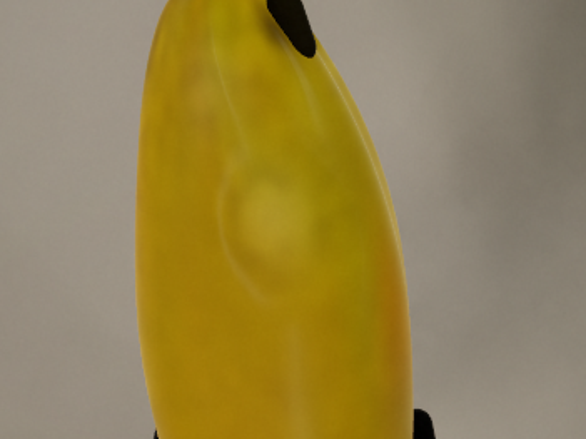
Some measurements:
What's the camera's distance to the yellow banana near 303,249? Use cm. It's 8.3 centimeters away.
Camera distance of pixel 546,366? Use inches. Roughly 13.9 inches from the viewpoint.
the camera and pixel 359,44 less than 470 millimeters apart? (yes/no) yes
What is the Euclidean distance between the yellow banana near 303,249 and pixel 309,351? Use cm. It comes to 1.2 centimeters.
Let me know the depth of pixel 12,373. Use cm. The camera is 36.3 centimeters from pixel 12,373.
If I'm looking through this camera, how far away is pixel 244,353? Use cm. I'd estimate 9.0 centimeters.
